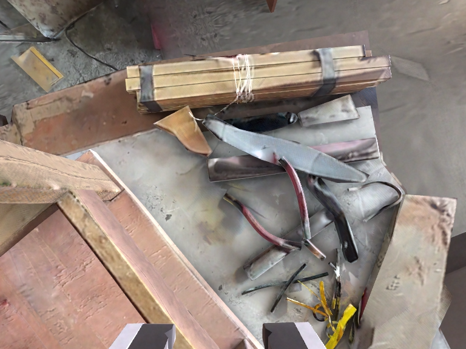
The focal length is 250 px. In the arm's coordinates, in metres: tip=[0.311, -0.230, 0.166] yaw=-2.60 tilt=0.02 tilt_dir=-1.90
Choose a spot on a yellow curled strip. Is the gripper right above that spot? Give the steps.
Yellow curled strip: at (337, 332)
Where the gripper would land: (221, 228)
Offset right in the picture ~ 0.157 m
Offset up in the picture ~ -0.135 m
Picture right, in the arm's axes = (cos(yaw), sin(yaw)) = (cos(-2.60), sin(-2.60)) = (-0.857, -0.516)
Picture up, in the arm's axes = (-sin(yaw), cos(yaw)) = (0.516, -0.857)
Move = offset right * picture right + offset up * picture up = 0.157 * (-0.857, -0.516) + (-0.135) * (0.516, -0.857) = (-0.204, 0.035) m
Goal = tip + move = (0.311, -0.230) + (-0.204, 0.035) = (0.107, -0.195) m
Distance to move = sqrt((-0.204)**2 + 0.035**2) = 0.207 m
Lined up (within 0.02 m)? 0.207 >= 0.02, so no
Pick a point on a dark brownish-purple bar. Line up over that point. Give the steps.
Dark brownish-purple bar: at (252, 166)
Where the gripper would land: (221, 228)
Offset right in the picture ~ 0.039 m
Offset up in the picture ~ 0.085 m
Picture right, in the arm's axes = (cos(yaw), sin(yaw)) = (cos(-2.60), sin(-2.60)) = (-0.857, -0.516)
Picture up, in the arm's axes = (-sin(yaw), cos(yaw)) = (0.516, -0.857)
Move = offset right * picture right + offset up * picture up = 0.039 * (-0.857, -0.516) + 0.085 * (0.516, -0.857) = (0.010, -0.093) m
Goal = tip + move = (0.311, -0.230) + (0.010, -0.093) = (0.321, -0.323) m
Distance to move = sqrt(0.010**2 + (-0.093)**2) = 0.094 m
Lined up already (within 0.02 m)? 0.094 >= 0.02, so no
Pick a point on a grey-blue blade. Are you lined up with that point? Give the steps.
Grey-blue blade: at (301, 154)
Where the gripper would land: (221, 228)
Offset right in the picture ~ 0.106 m
Offset up in the picture ~ 0.102 m
Picture right, in the arm's axes = (cos(yaw), sin(yaw)) = (cos(-2.60), sin(-2.60)) = (-0.857, -0.516)
Picture up, in the arm's axes = (-sin(yaw), cos(yaw)) = (0.516, -0.857)
Move = offset right * picture right + offset up * picture up = 0.106 * (-0.857, -0.516) + 0.102 * (0.516, -0.857) = (-0.038, -0.142) m
Goal = tip + move = (0.311, -0.230) + (-0.038, -0.142) = (0.273, -0.372) m
Distance to move = sqrt((-0.038)**2 + (-0.142)**2) = 0.147 m
Lined up (within 0.02 m)? 0.147 >= 0.02, so no
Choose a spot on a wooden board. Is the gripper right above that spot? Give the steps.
Wooden board: at (403, 315)
Where the gripper would land: (221, 228)
Offset right in the picture ~ 0.245 m
Offset up in the picture ~ -0.111 m
Picture right, in the arm's axes = (cos(yaw), sin(yaw)) = (cos(-2.60), sin(-2.60)) = (-0.857, -0.516)
Picture up, in the arm's axes = (-sin(yaw), cos(yaw)) = (0.516, -0.857)
Move = offset right * picture right + offset up * picture up = 0.245 * (-0.857, -0.516) + (-0.111) * (0.516, -0.857) = (-0.267, -0.031) m
Goal = tip + move = (0.311, -0.230) + (-0.267, -0.031) = (0.044, -0.261) m
Distance to move = sqrt((-0.267)**2 + (-0.031)**2) = 0.269 m
Lined up (within 0.02 m)? 0.269 >= 0.02, so no
